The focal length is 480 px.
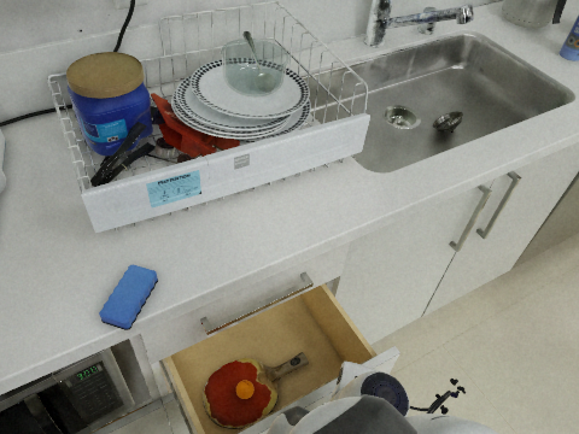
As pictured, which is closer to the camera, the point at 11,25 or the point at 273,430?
the point at 273,430

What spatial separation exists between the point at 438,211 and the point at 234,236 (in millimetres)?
531

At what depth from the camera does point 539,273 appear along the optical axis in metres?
1.99

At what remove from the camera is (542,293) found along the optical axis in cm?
192.5

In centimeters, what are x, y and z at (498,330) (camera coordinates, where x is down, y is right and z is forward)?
(42.4, 77.8, 179.7)

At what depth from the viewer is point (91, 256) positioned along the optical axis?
2.794 feet

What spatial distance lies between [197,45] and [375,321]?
3.088ft

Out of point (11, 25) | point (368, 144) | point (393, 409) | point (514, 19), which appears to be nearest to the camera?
point (393, 409)

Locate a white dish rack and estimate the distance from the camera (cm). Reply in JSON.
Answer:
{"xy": [118, 209], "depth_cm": 83.2}

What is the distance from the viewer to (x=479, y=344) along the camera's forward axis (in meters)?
1.75

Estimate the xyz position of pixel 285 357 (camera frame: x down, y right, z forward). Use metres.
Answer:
(0.338, -0.010, 1.155)

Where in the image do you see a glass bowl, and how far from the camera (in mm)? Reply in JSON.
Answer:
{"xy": [267, 78], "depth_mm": 1009}

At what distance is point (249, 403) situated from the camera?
1064mm

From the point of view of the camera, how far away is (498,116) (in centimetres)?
146.0

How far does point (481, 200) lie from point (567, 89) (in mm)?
458

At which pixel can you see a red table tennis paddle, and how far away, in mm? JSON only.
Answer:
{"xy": [229, 409], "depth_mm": 1054}

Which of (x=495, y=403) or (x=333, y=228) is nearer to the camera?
(x=333, y=228)

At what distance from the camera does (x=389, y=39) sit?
145.4 cm

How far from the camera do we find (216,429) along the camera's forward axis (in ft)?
3.39

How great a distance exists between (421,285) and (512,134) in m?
0.52
